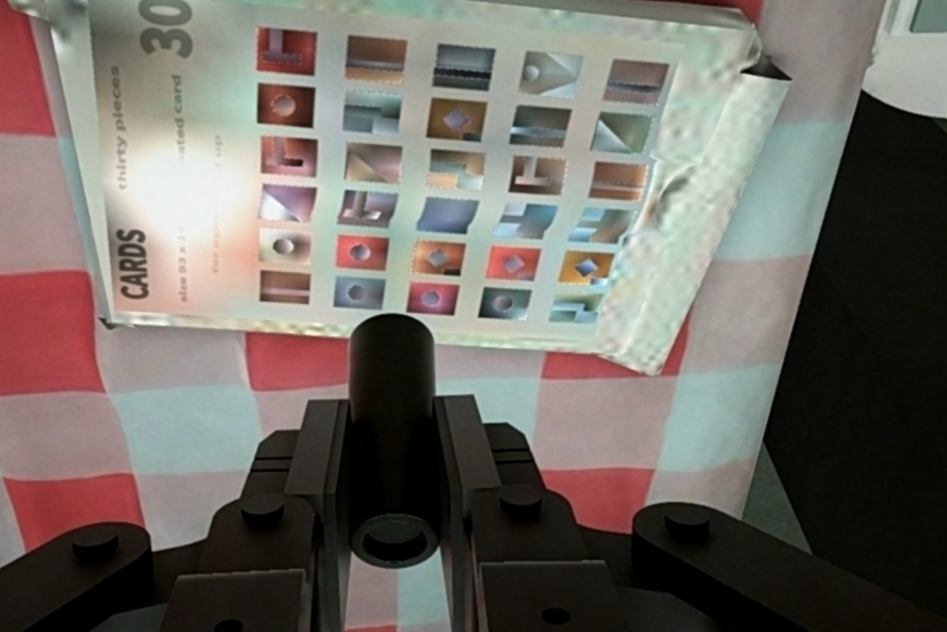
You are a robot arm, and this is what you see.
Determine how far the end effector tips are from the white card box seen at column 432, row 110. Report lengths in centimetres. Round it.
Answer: Distance is 9 cm.
